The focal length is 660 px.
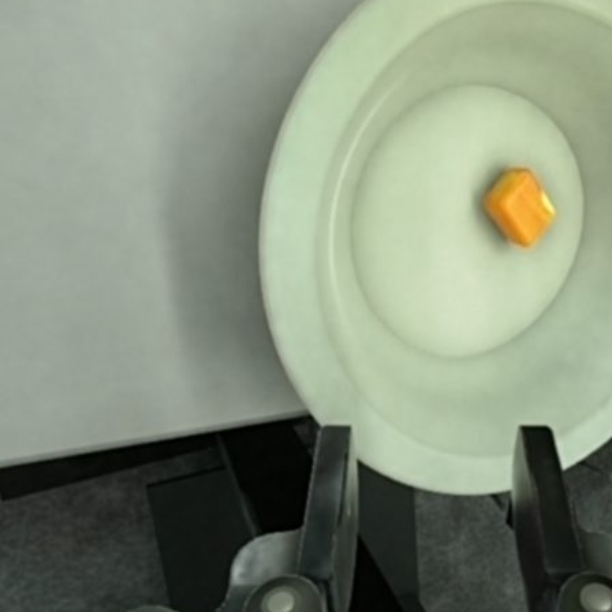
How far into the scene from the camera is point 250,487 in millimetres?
728

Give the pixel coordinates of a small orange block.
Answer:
(527, 202)

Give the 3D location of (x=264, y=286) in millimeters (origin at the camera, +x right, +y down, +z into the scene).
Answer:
(-9, -4, 166)

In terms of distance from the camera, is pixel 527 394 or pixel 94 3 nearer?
pixel 94 3

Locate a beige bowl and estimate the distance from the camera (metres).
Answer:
(430, 126), 0.203 metres

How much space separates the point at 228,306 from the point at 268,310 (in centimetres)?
4.0

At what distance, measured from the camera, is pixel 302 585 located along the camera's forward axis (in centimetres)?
10.6

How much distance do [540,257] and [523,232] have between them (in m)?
0.024

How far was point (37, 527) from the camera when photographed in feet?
3.247

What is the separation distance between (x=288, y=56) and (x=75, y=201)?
2.72 inches

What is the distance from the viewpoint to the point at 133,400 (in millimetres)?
205

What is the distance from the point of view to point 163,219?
0.195m

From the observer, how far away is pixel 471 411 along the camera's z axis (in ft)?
0.691

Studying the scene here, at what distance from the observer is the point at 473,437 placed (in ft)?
0.662

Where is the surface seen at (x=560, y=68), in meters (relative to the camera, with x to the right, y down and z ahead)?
(0.079, -0.073, 0.196)

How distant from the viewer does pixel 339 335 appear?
0.179 meters

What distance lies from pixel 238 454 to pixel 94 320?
62.9cm
